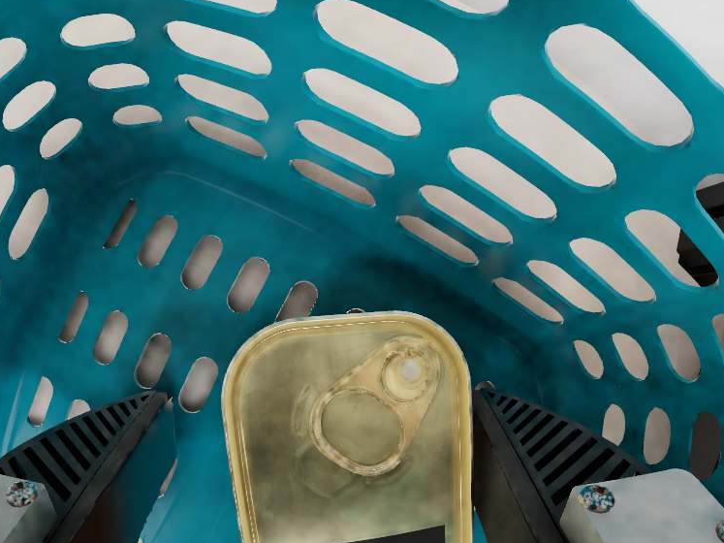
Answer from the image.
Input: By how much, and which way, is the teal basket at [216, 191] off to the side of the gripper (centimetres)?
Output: 3.5 cm to the left
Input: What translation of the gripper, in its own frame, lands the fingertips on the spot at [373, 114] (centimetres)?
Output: 1.9 cm to the right, then 9.7 cm up, then 5.7 cm forward
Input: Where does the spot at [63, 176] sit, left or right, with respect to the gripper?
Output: left
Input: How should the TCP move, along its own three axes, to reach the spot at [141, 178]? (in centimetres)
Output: 6.2 cm to the left, then 7.6 cm up, then 3.0 cm forward
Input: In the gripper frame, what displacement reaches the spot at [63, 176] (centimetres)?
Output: 7.9 cm to the left, then 7.9 cm up, then 0.5 cm forward
